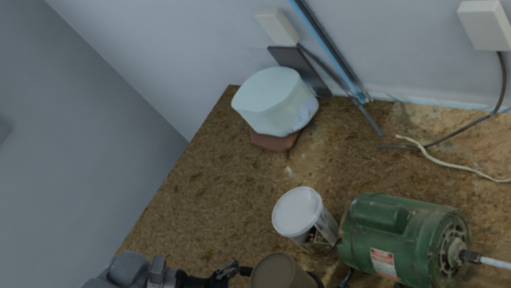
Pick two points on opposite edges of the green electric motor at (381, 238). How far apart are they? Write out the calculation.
Real size ~ 23.6 cm
Endpoints: (339, 231), (457, 253)
Apparent size = sqrt((457 - 339)**2 + (253 - 231)**2) = 120 px
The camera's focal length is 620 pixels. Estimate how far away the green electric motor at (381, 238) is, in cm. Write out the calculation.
Distance from the camera = focal length * real size / apparent size = 620 * 23.6 / 120 = 121.9 cm
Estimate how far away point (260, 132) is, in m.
1.840
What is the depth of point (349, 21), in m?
1.447
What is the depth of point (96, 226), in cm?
270.7
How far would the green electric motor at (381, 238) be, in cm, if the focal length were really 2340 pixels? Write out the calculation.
Distance from the camera = focal length * real size / apparent size = 2340 * 23.6 / 120 = 460.2 cm
